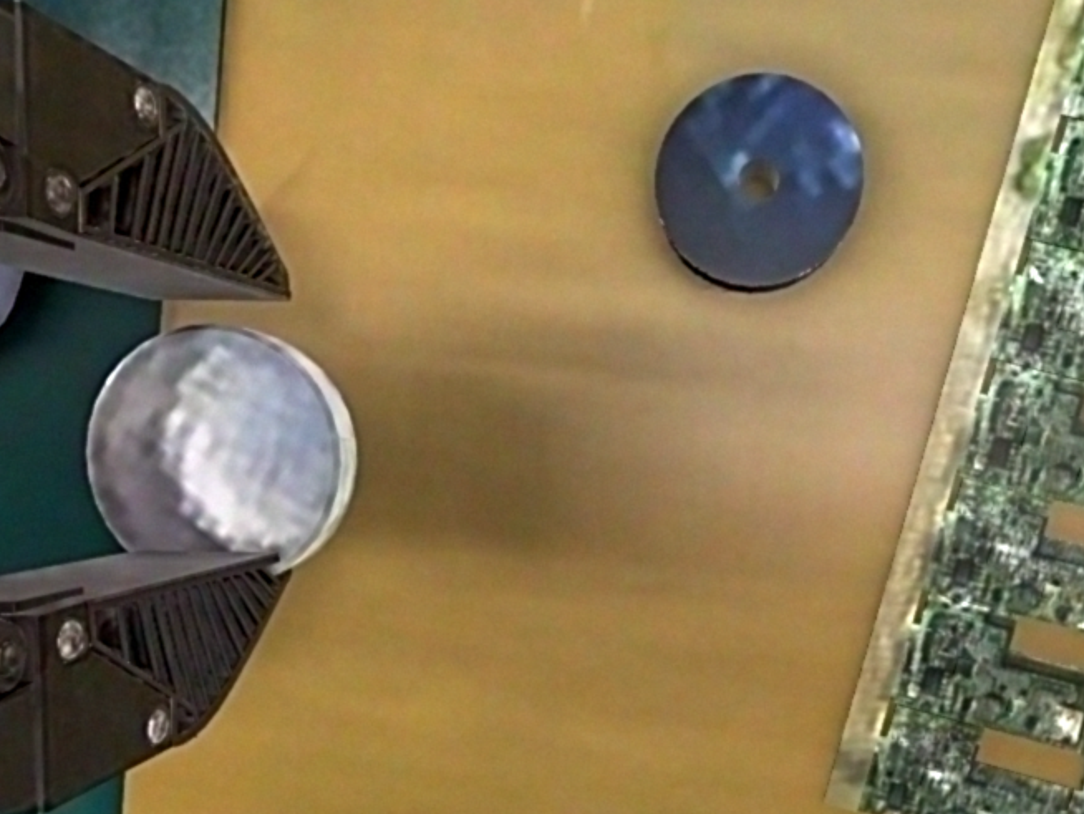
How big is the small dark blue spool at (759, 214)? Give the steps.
True span ≈ 4.2 cm
Edges: (759, 72), (759, 293)
Span in pixels = 293 - 72 = 221 px
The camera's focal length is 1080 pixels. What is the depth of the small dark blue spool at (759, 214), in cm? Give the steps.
Distance from the camera = focal length · true span / span in pixels = 1080 · 4.2 / 221 = 20.5 cm
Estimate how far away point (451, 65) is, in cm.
23.0
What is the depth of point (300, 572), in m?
0.243
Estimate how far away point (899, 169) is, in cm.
22.2
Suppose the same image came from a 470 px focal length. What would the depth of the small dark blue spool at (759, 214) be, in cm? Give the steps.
Distance from the camera = focal length · true span / span in pixels = 470 · 4.2 / 221 = 8.9 cm
